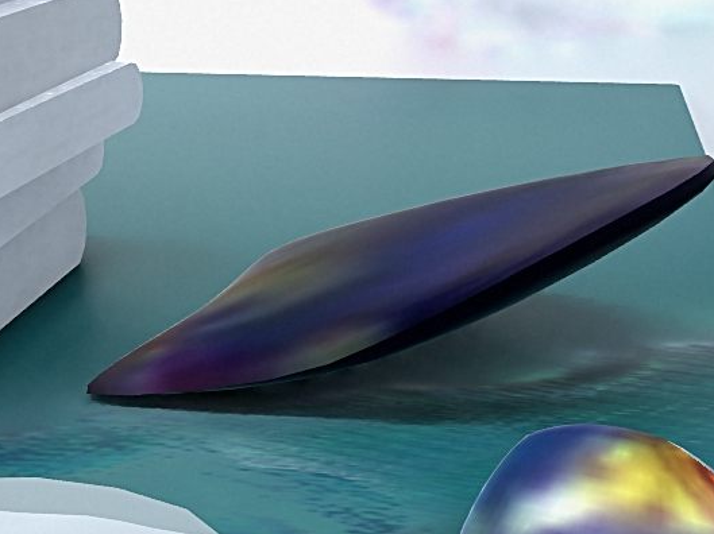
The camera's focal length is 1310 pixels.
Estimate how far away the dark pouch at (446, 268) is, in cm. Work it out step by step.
Actual span ≈ 28.4 cm
Endpoints: (121, 357), (686, 203)
Apparent span = √((686 − 121)² + (357 − 203)²) = 586 px
Depth = focal length × actual span / apparent span = 1310 × 28.4 / 586 = 63.5 cm
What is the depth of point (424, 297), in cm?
59.4
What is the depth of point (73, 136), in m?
0.71
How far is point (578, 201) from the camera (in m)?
0.64
